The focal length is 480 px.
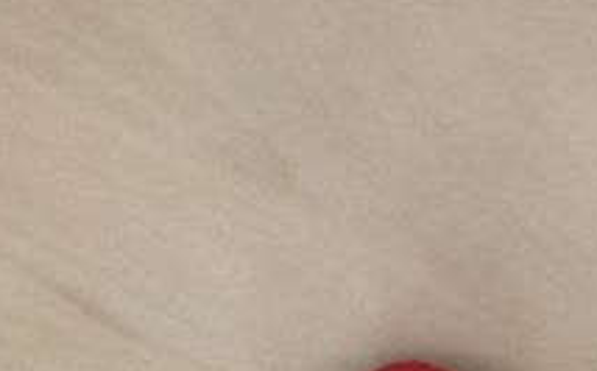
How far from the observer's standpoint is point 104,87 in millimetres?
86

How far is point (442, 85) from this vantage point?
7.3cm

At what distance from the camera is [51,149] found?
3.68 inches

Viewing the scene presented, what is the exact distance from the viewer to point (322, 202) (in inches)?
3.43

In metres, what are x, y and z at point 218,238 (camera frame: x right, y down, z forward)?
(-0.012, 0.009, 0.095)

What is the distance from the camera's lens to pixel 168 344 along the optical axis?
0.107 m

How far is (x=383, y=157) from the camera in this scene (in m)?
0.081

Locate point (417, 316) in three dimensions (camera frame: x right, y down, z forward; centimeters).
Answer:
(2.4, 2.5, 9.3)

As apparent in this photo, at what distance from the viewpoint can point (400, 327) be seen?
0.312 ft

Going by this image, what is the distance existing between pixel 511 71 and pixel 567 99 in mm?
11

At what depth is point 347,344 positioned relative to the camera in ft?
0.326

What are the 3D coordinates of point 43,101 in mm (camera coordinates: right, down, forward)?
(-39, -15, 90)

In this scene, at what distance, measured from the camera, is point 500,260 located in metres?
0.085

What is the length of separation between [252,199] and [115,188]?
23 mm
